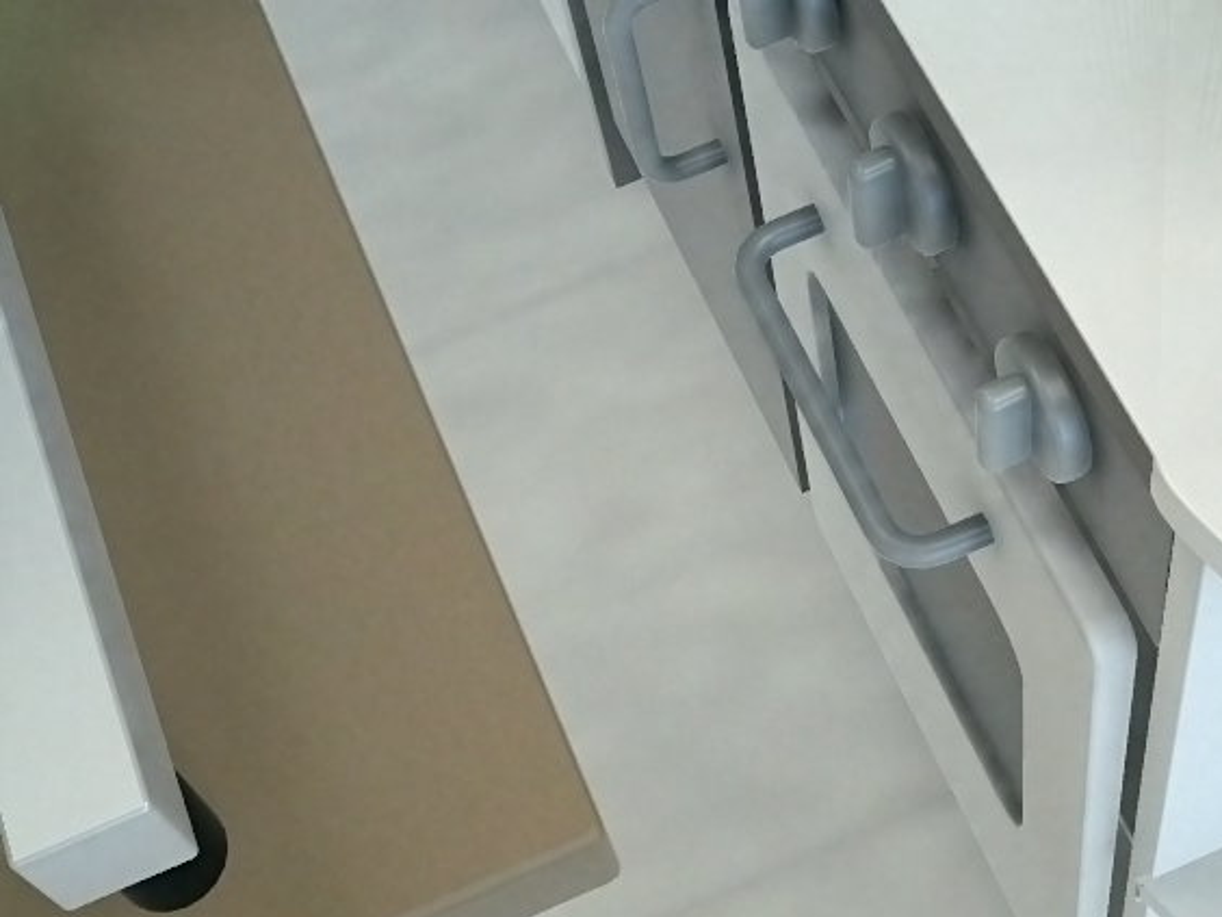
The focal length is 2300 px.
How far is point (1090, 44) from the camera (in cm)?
51.4
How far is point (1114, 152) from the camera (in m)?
0.500
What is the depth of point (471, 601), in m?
0.359
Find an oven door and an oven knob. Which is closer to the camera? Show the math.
Oven door: pixel (1008, 562), depth ≈ 60.8 cm
Oven knob: pixel (1034, 376), depth ≈ 52.0 cm
Depths: 52.0 < 60.8
Closer: oven knob
